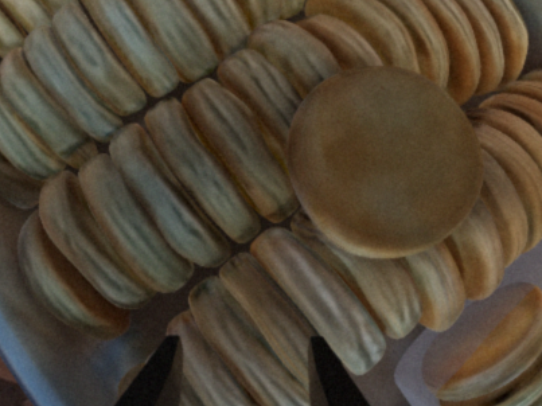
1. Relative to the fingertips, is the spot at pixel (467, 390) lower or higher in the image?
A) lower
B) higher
A)
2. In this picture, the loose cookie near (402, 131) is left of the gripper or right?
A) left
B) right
B)
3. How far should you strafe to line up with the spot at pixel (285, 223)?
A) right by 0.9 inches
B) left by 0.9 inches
A)
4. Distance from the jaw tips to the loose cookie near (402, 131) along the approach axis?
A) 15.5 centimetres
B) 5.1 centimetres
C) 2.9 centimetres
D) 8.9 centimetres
D)
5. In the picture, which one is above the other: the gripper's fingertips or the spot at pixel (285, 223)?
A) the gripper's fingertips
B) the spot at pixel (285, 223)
B)
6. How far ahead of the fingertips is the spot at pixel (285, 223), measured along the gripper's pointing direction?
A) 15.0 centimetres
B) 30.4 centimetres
A)
